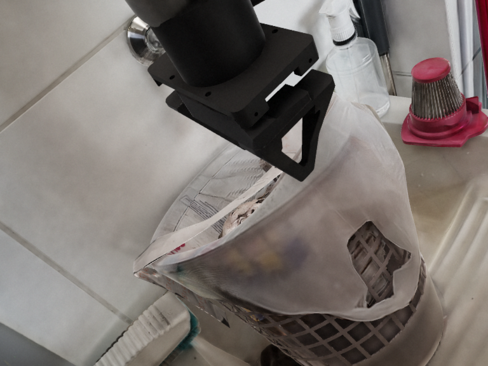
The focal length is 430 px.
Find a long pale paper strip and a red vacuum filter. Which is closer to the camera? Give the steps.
Long pale paper strip: pixel (157, 244), depth: about 44.4 cm
Red vacuum filter: pixel (427, 124), depth: about 59.2 cm
Depths: 44.4 < 59.2
Closer: long pale paper strip
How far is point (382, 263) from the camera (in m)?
0.415
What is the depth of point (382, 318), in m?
0.428
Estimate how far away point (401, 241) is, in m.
0.418
